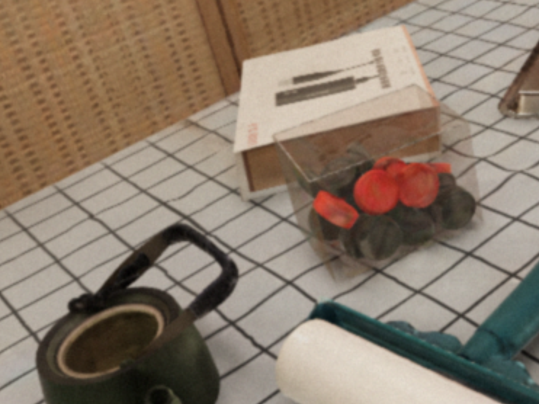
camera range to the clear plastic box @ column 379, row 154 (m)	0.50
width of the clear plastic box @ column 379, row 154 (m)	0.13
